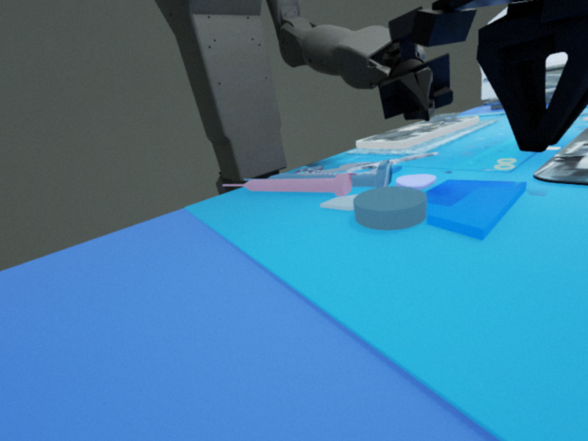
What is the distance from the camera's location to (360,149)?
0.30 m

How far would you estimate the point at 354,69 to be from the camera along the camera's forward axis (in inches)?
21.67

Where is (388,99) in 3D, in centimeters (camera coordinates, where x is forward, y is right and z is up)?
(42.6, 15.8, 20.2)

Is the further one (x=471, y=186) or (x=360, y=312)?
(x=471, y=186)

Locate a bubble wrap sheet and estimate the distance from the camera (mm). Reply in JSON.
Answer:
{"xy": [437, 144], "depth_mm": 244}

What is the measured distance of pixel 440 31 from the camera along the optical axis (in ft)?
0.70

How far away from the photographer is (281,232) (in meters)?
0.14

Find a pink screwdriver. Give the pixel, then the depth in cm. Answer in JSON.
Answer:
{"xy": [294, 185], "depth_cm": 18.9}

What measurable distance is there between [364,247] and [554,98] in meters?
0.16

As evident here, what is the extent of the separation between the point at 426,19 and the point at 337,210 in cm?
19.3

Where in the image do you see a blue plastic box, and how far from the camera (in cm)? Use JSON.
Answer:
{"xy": [473, 218], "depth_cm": 10.2}

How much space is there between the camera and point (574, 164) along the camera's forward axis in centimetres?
13.7

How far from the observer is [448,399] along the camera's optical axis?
0.164ft

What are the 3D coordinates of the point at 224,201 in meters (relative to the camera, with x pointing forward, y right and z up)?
(0.212, -0.058, 0.015)

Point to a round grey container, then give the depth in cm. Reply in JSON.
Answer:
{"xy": [386, 215], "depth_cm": 11.2}

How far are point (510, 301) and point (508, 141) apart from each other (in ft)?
0.70

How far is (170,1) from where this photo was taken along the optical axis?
0.62 meters

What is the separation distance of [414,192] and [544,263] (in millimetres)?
57

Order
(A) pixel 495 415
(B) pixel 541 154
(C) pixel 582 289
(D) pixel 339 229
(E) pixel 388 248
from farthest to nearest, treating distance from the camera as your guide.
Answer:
(B) pixel 541 154 > (D) pixel 339 229 > (E) pixel 388 248 > (C) pixel 582 289 > (A) pixel 495 415

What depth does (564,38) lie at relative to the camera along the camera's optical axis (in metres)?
0.14

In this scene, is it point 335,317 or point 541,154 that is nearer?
point 335,317
